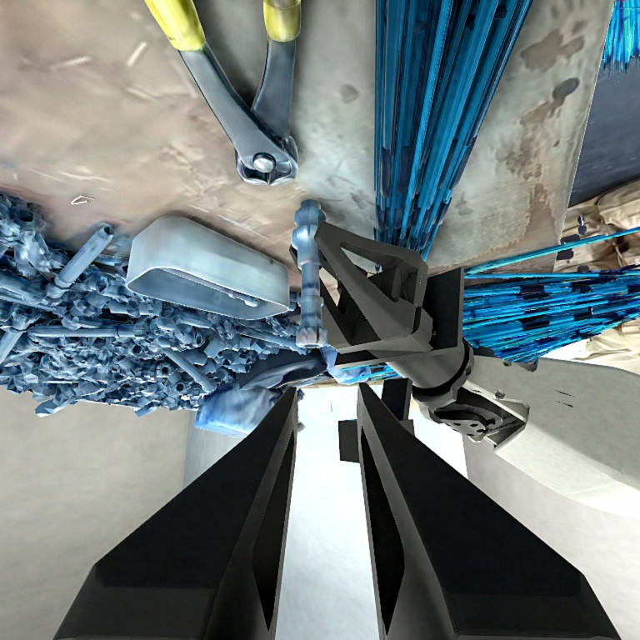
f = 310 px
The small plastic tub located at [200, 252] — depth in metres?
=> About 0.205 meters.
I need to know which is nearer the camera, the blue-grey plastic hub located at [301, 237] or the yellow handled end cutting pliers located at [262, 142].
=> The yellow handled end cutting pliers.
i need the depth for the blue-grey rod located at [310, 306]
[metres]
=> About 0.174 meters.
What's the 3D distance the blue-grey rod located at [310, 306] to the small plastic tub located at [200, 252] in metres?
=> About 0.088 meters.
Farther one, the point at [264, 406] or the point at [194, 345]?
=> The point at [264, 406].
